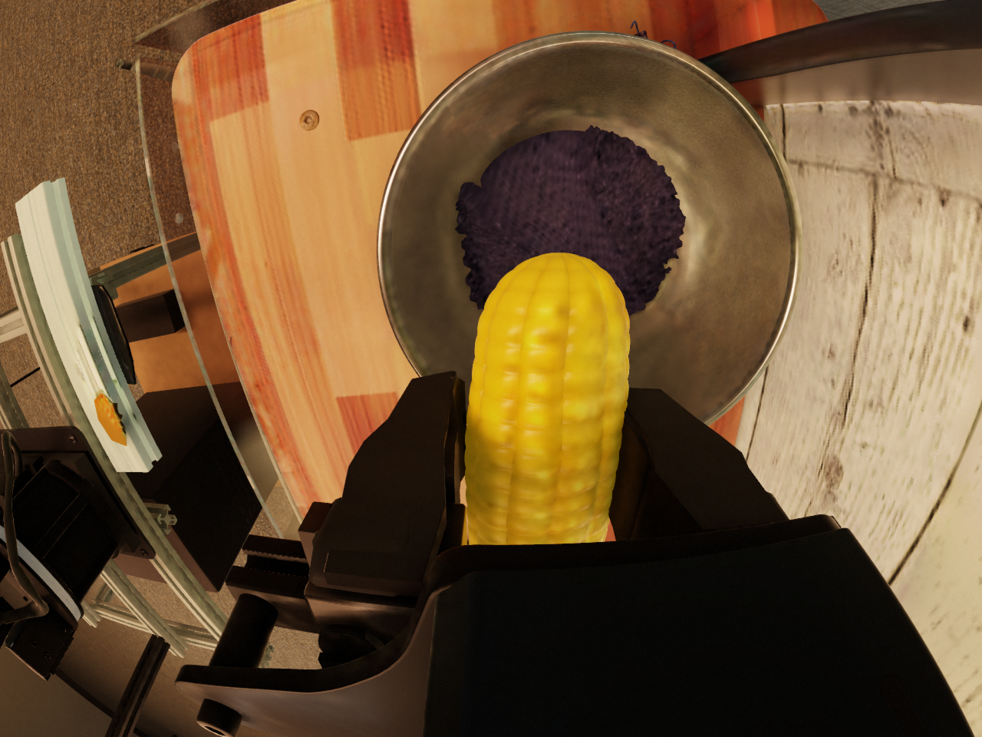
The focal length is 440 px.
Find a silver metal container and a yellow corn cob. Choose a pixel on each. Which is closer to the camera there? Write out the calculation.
Silver metal container: at (760, 258), depth ≈ 11.8 cm
Yellow corn cob: at (539, 365), depth ≈ 6.6 cm
Compare the depths: 6.6 < 11.8
Closer to the camera: yellow corn cob
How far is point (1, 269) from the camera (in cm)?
63.7
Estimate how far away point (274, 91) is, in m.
0.13
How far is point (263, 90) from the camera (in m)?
0.13
